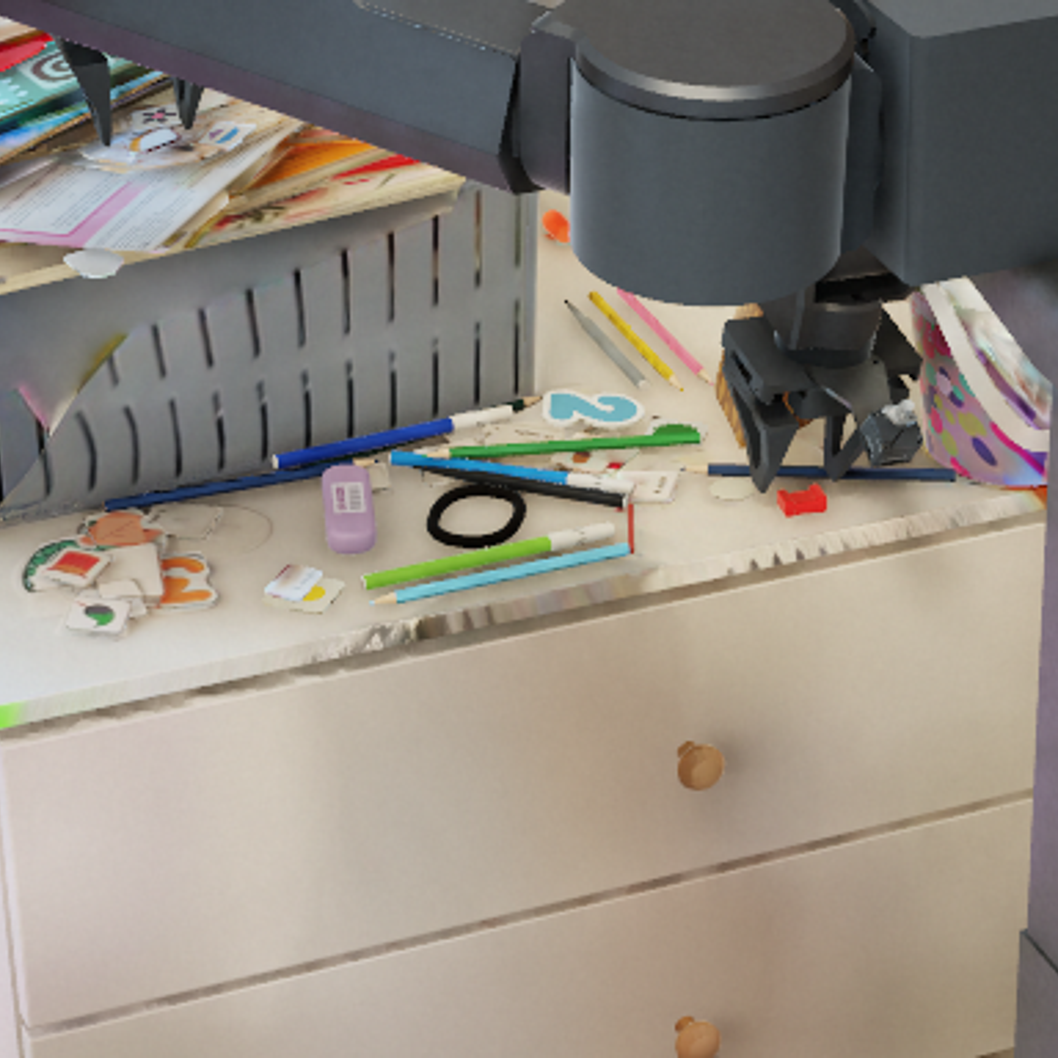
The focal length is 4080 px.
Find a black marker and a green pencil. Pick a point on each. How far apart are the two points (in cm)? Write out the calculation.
Black marker: pixel (453, 472), depth ≈ 243.1 cm
Green pencil: pixel (629, 444), depth ≈ 246.1 cm
Offset across the image ≈ 10.7 cm
Depth offset = 246.1 − 243.1 = 3.0 cm
Total distance = √(offset across the image² + depth offset²) = √(10.7² + 3.0²) = 11.1 cm
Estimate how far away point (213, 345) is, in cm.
239.8
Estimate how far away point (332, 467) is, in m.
2.421
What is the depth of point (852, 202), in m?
1.774
